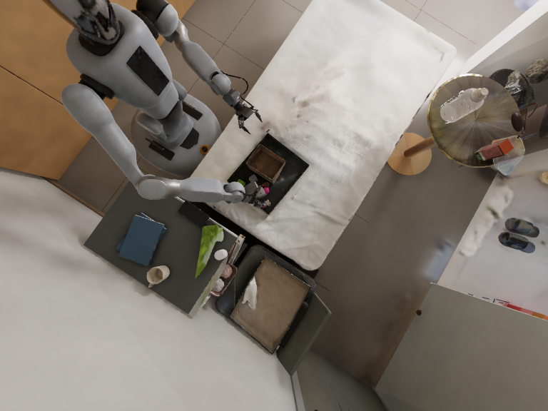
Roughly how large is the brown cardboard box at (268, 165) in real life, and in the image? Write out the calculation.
True size: about 20.2 cm
Endpoints: (251, 154), (279, 172)
Size in pixels = sqrt((279 - 251)^2 + (172 - 154)^2) = 33 px
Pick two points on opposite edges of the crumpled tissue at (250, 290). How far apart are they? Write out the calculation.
True size: about 15.2 cm
Endpoints: (248, 301), (254, 276)
Size in pixels = sqrt((254 - 248)^2 + (301 - 276)^2) = 26 px
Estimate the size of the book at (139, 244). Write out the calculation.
True size: about 21.4 cm
Endpoints: (133, 261), (149, 219)
Size in pixels = sqrt((149 - 133)^2 + (261 - 219)^2) = 45 px
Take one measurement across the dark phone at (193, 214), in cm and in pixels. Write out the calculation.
True size: about 15.5 cm
Endpoints: (181, 205), (205, 222)
Size in pixels = sqrt((205 - 181)^2 + (222 - 205)^2) = 29 px
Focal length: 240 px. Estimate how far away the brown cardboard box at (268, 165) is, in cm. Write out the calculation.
Distance = focal length * true size / size in pixels = 240 * 20.2 / 33 = 146.9 cm
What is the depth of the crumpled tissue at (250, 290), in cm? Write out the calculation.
Distance = focal length * true size / size in pixels = 240 * 15.2 / 26 = 140.3 cm
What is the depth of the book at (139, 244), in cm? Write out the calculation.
Distance = focal length * true size / size in pixels = 240 * 21.4 / 45 = 114.1 cm
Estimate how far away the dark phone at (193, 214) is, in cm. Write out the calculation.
Distance = focal length * true size / size in pixels = 240 * 15.5 / 29 = 128.3 cm
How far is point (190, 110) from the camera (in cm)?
164.9
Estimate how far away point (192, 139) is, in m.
1.630
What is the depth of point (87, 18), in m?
0.609
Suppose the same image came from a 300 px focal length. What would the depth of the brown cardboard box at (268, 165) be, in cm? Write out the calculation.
Distance = focal length * true size / size in pixels = 300 * 20.2 / 33 = 183.6 cm
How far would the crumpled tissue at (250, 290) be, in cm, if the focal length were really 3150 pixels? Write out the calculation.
Distance = focal length * true size / size in pixels = 3150 * 15.2 / 26 = 1841.5 cm
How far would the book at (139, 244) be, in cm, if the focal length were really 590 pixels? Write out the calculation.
Distance = focal length * true size / size in pixels = 590 * 21.4 / 45 = 280.6 cm
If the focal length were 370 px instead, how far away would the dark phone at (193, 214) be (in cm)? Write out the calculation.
Distance = focal length * true size / size in pixels = 370 * 15.5 / 29 = 197.8 cm
